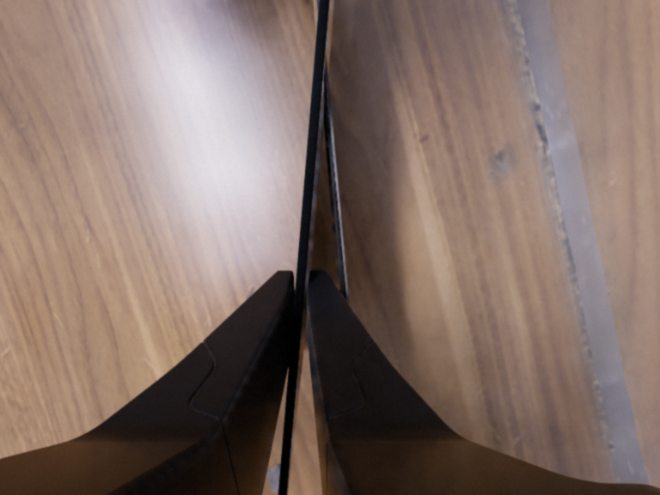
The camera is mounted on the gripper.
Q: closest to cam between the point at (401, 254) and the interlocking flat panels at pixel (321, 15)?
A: The interlocking flat panels at pixel (321, 15)
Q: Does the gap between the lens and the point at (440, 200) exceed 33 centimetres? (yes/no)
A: No
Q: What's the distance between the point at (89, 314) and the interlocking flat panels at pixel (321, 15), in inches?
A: 8.3 inches
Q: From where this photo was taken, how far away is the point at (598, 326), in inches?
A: 8.7 inches
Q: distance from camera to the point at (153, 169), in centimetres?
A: 20.6 centimetres
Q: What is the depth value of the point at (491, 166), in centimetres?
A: 21.0 centimetres
